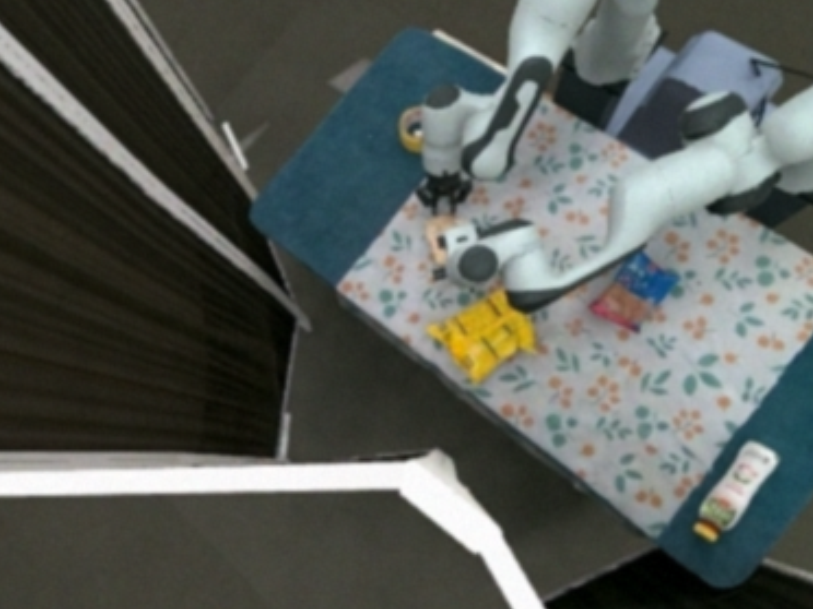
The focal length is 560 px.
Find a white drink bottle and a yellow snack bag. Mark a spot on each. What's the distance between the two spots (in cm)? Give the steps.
White drink bottle: pixel (757, 459), depth: about 112.2 cm
Yellow snack bag: pixel (473, 348), depth: about 125.2 cm
Difference across the image: about 57.7 cm
Depth difference = 125.2 - 112.2 = 13.0 cm
Straight-line distance = sqrt(difference across the image^2 + depth difference^2) = sqrt(57.7^2 + 13.0^2) = 59.1 cm
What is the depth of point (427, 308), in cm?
135.4
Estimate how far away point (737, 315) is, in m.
1.240
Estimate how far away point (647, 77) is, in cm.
176.2
